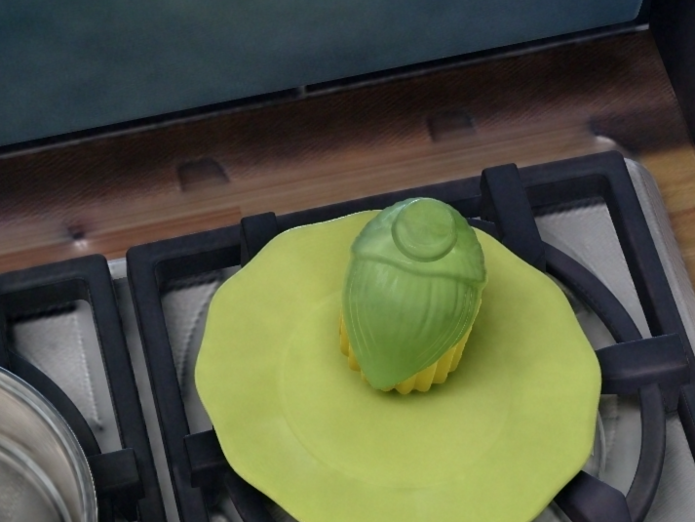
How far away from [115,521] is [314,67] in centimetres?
12.7

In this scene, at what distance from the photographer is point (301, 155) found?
2.420ft

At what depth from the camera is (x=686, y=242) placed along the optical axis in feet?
2.366

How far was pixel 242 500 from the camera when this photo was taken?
65.3cm

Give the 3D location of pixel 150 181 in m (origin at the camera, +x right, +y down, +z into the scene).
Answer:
(-0.054, -0.022, 0.733)

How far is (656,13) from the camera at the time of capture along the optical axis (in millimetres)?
747

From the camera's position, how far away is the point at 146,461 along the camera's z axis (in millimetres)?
663

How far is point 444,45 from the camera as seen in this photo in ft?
2.266

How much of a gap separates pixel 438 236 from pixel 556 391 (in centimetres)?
6.0

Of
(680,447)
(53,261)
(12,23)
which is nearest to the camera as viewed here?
(12,23)

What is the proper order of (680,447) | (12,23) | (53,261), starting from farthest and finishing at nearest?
1. (53,261)
2. (680,447)
3. (12,23)

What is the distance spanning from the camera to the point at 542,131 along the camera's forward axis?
74.1 cm

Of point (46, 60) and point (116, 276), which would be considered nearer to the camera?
point (46, 60)

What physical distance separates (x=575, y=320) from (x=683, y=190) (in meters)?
0.079

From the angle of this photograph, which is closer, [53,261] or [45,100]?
[45,100]

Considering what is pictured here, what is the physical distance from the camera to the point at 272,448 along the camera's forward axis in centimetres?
64.2

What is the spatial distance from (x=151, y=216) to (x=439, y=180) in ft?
0.262

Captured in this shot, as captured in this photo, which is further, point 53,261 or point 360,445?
point 53,261

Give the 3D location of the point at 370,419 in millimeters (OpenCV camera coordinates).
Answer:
(6, 39, 652)

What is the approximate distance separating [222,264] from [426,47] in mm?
79

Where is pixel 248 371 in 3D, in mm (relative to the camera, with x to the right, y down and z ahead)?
(-24, 27, 653)

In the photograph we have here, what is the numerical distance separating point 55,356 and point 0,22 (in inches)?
3.96

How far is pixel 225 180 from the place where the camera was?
734 mm
